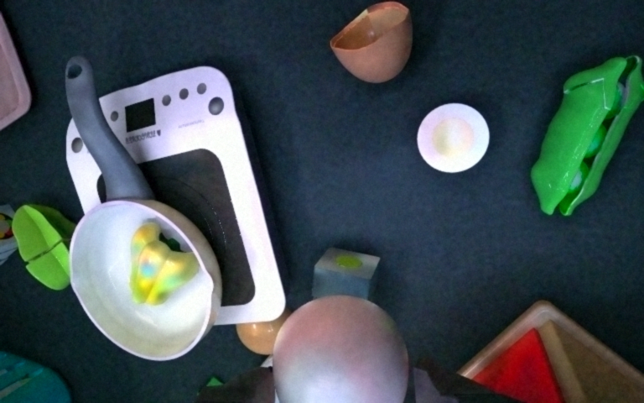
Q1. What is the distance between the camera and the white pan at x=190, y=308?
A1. around 29.4 cm

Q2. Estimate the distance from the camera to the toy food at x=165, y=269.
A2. around 26.6 cm

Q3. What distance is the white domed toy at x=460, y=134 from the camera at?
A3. around 22.4 cm

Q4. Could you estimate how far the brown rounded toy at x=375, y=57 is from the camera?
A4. around 21.0 cm

